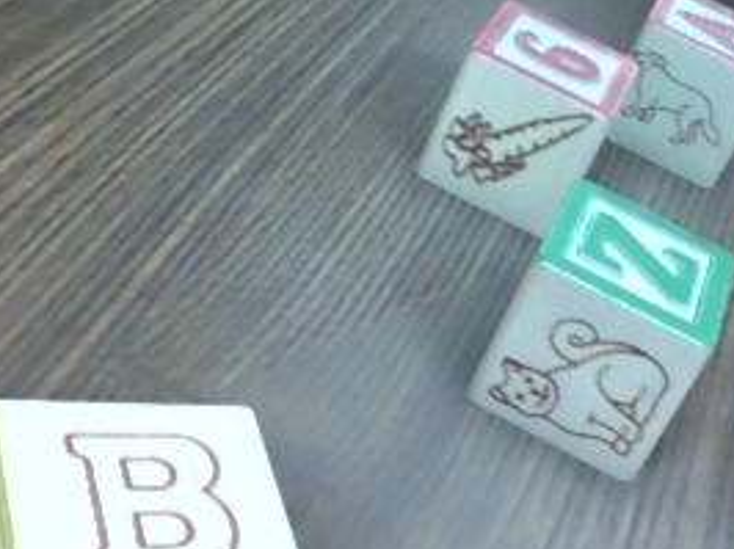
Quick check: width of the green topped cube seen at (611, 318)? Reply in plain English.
Around 3.0 cm across.
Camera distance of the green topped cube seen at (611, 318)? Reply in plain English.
Around 22.4 cm.
